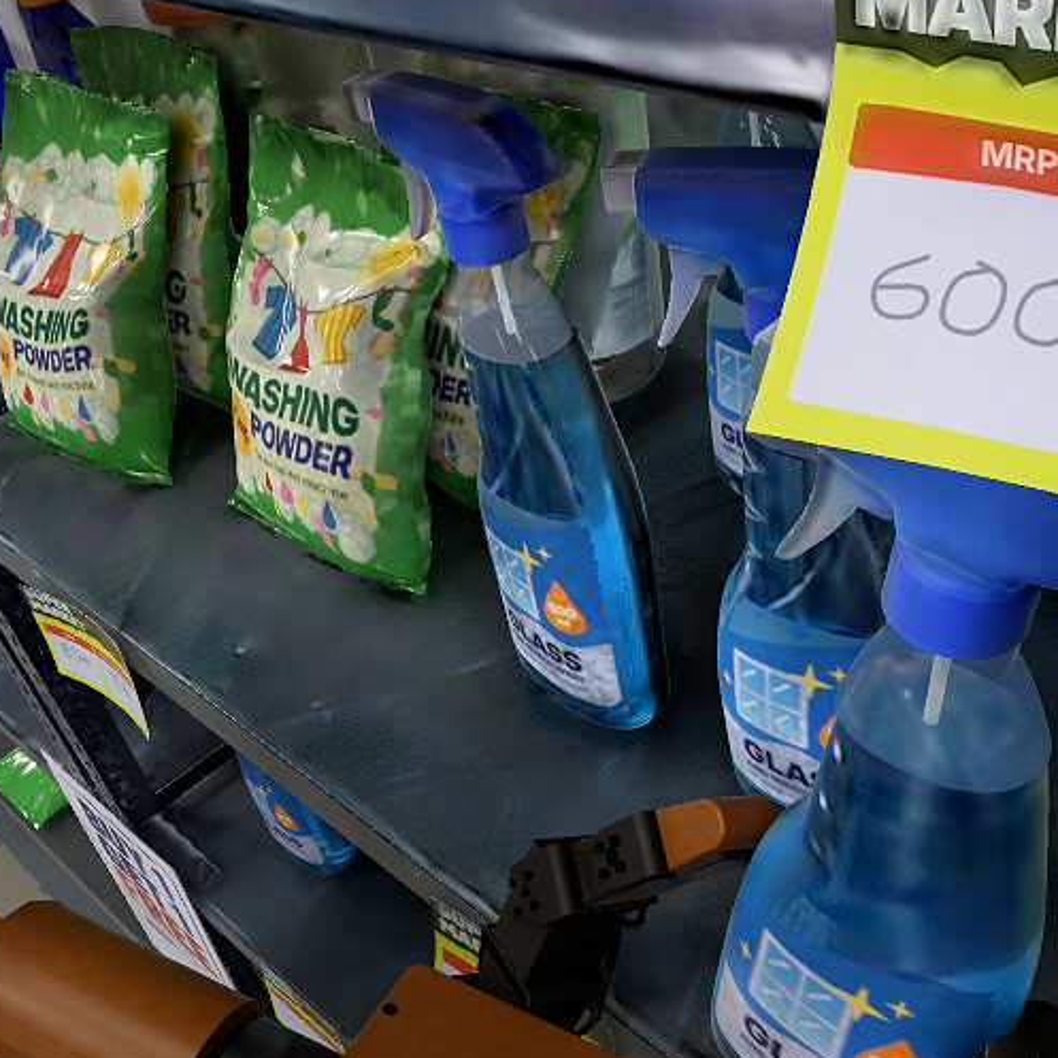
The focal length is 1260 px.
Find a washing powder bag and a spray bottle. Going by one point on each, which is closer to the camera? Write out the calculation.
Washing powder bag: at (305, 288), depth: about 63.8 cm
Spray bottle: at (829, 910), depth: about 33.2 cm
Comparison: 33.2 < 63.8
Closer: spray bottle
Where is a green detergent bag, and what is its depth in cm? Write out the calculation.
Location: (58, 350)
Opposite edges: (76, 87), (86, 463)
Apparent span = sqrt((86 - 76)^2 + (463 - 87)^2) = 376 px
Real span: about 22.2 cm
Distance from the camera = focal length * real span / apparent span = 1260 * 22.2 / 376 = 74.4 cm
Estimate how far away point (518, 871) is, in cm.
43.0
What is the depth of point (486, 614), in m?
0.653
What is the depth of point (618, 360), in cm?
76.2
